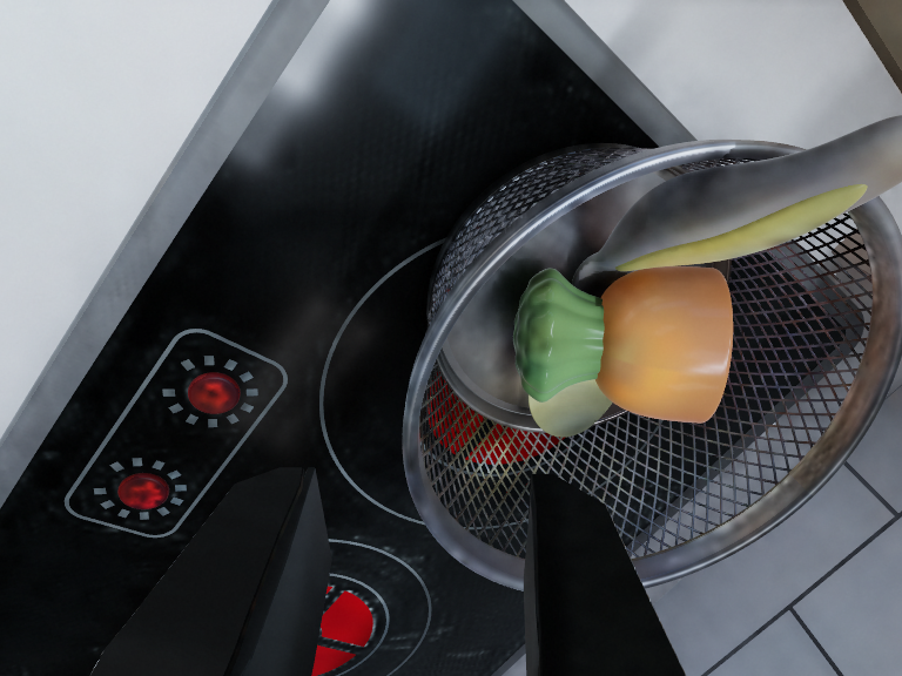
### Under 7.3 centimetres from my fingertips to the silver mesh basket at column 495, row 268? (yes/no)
yes

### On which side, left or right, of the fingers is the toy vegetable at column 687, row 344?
right

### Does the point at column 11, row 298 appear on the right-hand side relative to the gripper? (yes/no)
no

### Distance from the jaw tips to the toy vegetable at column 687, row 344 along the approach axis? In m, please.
0.040 metres

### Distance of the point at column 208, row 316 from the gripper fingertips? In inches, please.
3.1 inches

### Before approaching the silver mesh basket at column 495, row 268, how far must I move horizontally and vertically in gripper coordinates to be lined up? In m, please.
right by 0.012 metres / up by 0.038 metres

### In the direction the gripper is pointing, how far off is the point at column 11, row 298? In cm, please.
5.0 centimetres

